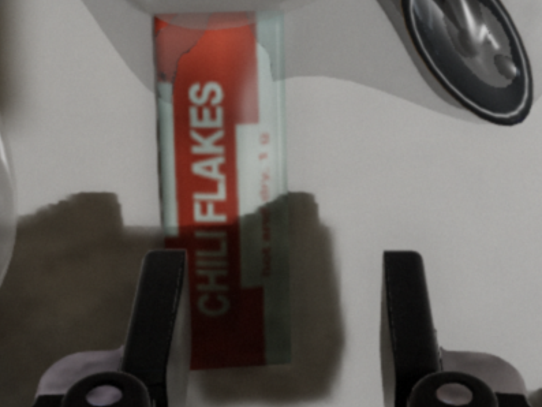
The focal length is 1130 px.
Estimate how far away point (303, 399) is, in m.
0.24
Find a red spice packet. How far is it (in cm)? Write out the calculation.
Pixel: (223, 89)
Opposite edges: (162, 199), (287, 194)
Size in the image = sqrt((287 - 162)**2 + (199 - 194)**2) = 125 px
True size ~ 2.5 cm
Depth = focal length * true size / size in the image = 1130 * 2.5 / 125 = 22.6 cm
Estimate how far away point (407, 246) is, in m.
0.23
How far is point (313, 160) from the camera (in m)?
0.23
